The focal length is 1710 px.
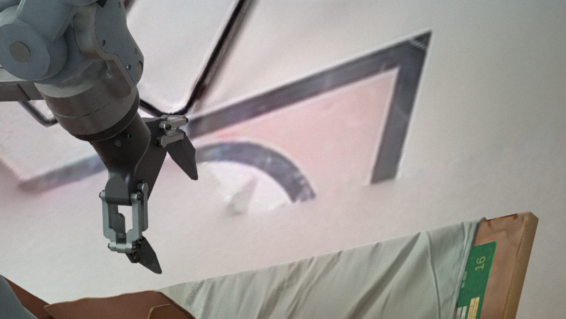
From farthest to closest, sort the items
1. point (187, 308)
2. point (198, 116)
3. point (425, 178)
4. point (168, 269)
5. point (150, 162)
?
point (198, 116) > point (168, 269) > point (425, 178) > point (187, 308) > point (150, 162)

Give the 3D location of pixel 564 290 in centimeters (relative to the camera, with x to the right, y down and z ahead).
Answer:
(38.1, 17.7, 231.6)

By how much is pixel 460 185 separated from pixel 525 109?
0.496ft

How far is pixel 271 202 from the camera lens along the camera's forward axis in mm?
2949

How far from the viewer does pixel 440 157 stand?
2.68m

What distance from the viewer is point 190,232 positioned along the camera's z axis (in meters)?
3.08

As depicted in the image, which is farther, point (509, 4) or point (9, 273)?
point (9, 273)

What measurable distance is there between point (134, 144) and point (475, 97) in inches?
51.27

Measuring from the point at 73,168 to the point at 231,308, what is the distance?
1.68 metres

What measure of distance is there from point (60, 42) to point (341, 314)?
1.818 ft

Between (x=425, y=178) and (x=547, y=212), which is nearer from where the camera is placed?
(x=547, y=212)

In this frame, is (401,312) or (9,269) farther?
(9,269)

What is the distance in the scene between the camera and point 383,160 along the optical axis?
109.50 inches

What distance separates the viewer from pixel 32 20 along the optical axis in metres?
1.32

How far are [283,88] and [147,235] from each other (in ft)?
1.23

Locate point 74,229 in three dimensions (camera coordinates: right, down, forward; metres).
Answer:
(-0.416, 0.138, 3.405)

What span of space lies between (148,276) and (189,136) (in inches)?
12.45

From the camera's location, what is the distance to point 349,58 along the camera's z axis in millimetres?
3026

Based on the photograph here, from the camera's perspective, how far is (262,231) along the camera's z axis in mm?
2920

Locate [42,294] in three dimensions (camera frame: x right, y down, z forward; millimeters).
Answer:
(-470, 265, 3348)

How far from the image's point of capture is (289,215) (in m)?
2.89

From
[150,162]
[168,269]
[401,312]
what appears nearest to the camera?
[150,162]

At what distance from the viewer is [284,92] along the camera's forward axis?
312.2 centimetres
